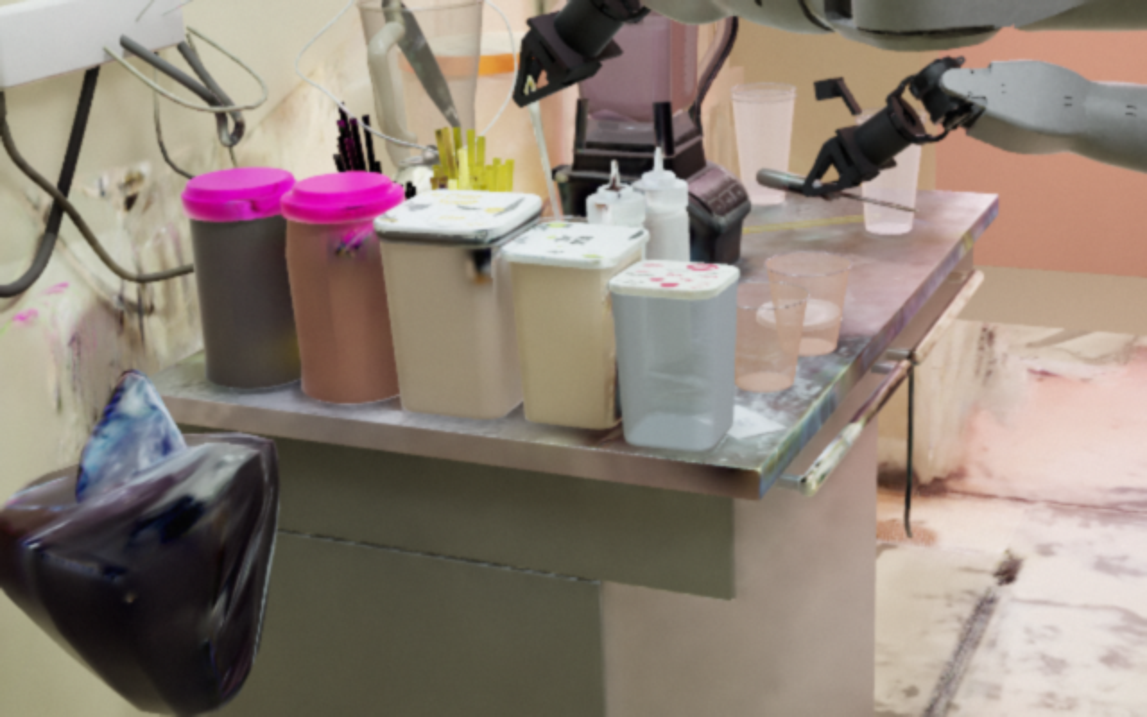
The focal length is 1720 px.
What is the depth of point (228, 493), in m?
1.535
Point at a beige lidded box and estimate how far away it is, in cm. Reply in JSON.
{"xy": [477, 345], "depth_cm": 169.7}
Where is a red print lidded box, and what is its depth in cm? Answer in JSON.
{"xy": [680, 406], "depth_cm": 160.5}
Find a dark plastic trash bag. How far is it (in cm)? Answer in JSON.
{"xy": [160, 612], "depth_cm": 150.1}
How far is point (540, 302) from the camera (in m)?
1.661
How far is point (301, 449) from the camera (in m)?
1.817
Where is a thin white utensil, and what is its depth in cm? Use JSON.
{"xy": [534, 115], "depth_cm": 179.4}
